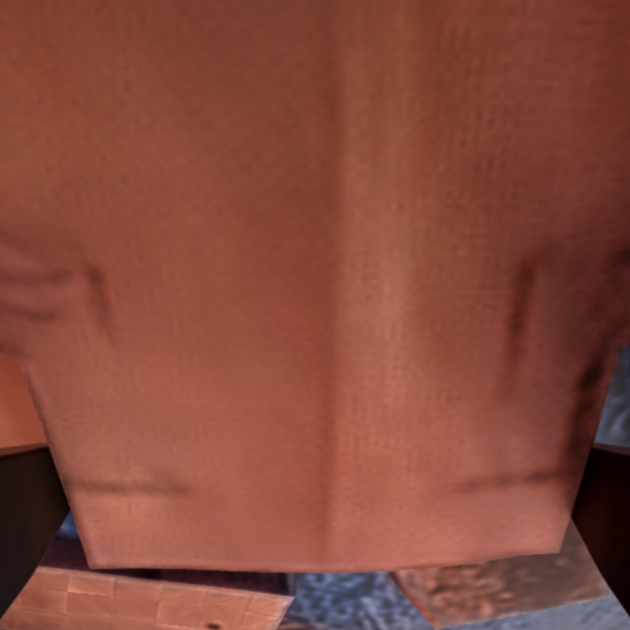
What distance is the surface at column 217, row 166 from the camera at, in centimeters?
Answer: roughly 6.3 cm
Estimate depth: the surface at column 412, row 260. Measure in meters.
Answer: roughly 0.068 m
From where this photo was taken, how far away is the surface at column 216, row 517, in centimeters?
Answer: roughly 8.9 cm
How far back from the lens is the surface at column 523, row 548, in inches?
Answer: roughly 3.6 in
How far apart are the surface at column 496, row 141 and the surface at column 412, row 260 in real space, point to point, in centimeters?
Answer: roughly 1.6 cm
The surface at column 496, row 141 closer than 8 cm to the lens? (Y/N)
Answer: Y
